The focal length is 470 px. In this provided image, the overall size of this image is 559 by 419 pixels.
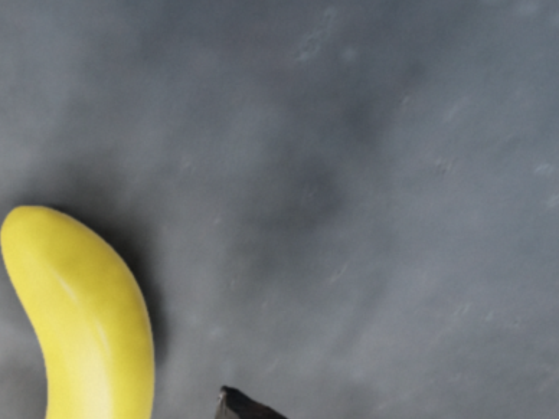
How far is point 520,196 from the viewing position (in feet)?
0.52

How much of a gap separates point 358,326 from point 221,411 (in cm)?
5.6

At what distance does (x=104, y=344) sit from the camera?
10.1 cm

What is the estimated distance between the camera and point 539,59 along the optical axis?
0.14 meters

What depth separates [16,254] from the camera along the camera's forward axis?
9.7 centimetres

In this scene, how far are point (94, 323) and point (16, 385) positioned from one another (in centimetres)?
5.9

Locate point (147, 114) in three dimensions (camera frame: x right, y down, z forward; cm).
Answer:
(-3.6, -2.5, 11.7)

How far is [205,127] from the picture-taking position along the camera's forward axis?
12.3cm

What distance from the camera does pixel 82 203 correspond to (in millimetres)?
119

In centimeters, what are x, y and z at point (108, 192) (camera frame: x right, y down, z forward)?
(-4.8, -0.4, 12.0)

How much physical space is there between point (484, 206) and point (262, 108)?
6.9cm

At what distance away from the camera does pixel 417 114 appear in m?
0.14

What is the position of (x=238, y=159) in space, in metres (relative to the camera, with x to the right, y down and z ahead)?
(-0.014, -0.014, 0.129)

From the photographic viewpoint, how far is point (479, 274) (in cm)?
16.3

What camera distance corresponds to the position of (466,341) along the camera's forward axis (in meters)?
0.17
